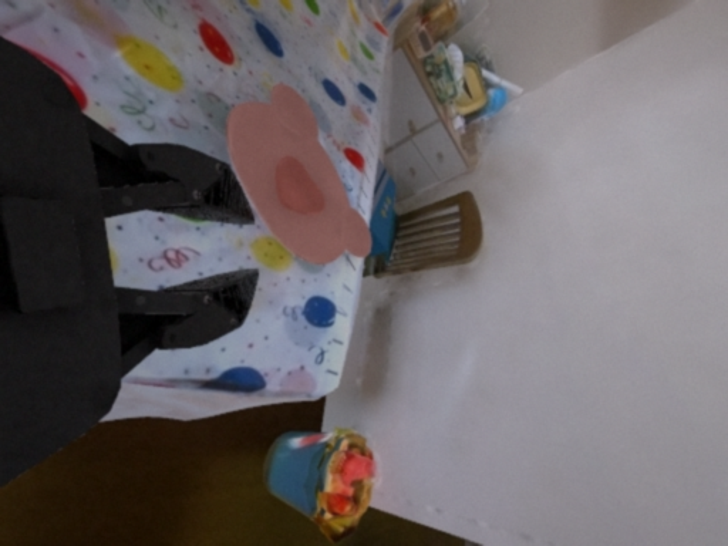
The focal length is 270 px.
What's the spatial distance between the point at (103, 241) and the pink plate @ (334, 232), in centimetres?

~31.2 cm

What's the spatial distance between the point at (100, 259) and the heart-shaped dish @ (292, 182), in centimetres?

~29.6 cm

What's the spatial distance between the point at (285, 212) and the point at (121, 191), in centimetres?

~24.1 cm

